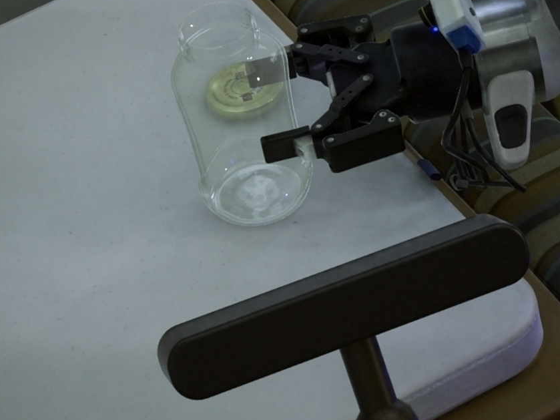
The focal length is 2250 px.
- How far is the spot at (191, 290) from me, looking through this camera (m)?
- It's about 1.69 meters away.
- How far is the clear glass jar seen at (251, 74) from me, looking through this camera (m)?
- It's about 1.64 meters away.
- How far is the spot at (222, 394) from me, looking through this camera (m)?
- It's about 1.61 meters away.
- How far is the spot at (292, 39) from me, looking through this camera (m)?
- It's about 1.95 meters away.
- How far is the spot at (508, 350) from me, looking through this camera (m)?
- It's about 1.60 meters away.
